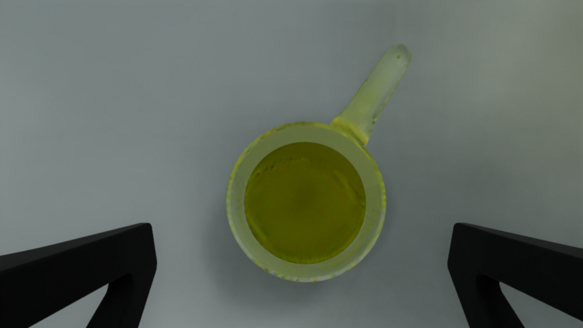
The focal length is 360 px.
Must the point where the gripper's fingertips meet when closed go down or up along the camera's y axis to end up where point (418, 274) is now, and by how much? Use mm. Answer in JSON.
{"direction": "down", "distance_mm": 24}

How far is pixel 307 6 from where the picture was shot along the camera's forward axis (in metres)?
0.172

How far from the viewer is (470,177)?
0.158 metres

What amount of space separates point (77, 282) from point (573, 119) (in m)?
0.195

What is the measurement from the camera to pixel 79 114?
0.165 meters

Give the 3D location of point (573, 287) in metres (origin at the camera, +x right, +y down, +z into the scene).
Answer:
(0.045, 0.020, 0.058)

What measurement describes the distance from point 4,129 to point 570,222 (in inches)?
9.92

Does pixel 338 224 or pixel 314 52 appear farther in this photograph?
pixel 314 52

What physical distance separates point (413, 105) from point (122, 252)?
0.435 feet

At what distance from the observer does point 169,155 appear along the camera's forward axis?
6.35 inches

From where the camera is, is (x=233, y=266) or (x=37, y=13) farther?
(x=37, y=13)

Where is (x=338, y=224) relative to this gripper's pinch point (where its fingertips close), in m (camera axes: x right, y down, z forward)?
(0.016, 0.002, 0.043)

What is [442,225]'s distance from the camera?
155 mm

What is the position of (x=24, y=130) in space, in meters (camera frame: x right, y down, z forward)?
(-0.120, -0.015, 0.164)

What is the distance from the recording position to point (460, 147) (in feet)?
0.526

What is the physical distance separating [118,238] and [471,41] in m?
0.168

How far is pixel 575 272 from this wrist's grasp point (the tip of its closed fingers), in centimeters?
6.0

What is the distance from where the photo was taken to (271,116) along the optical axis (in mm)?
164

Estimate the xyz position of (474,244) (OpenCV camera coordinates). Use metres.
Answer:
(0.044, 0.019, 0.086)

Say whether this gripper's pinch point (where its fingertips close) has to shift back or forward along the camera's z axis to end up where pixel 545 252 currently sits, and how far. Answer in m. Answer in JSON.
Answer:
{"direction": "back", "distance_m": 0.036}

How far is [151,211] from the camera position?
0.157m

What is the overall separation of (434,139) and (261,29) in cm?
9.4

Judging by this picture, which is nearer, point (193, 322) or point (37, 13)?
point (193, 322)

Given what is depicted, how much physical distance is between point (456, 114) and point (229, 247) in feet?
0.381

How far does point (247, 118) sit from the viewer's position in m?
0.164
